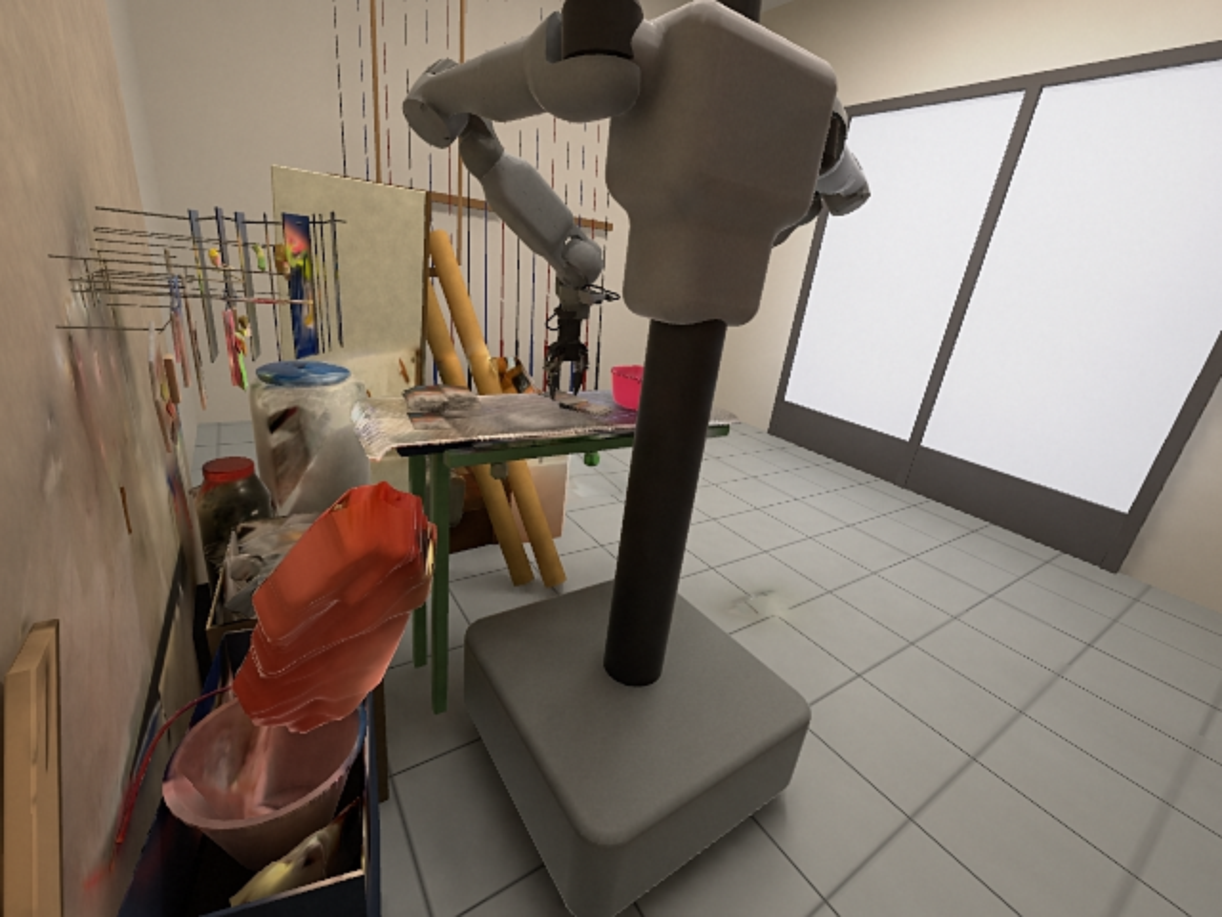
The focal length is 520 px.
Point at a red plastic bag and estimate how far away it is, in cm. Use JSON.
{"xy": [321, 614], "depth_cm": 51.5}
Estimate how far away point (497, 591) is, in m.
1.75
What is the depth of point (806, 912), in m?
0.96
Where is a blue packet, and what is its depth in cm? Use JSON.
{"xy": [291, 234], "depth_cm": 81.6}
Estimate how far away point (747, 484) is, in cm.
292.8
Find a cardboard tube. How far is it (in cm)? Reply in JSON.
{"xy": [457, 287], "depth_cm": 173.8}
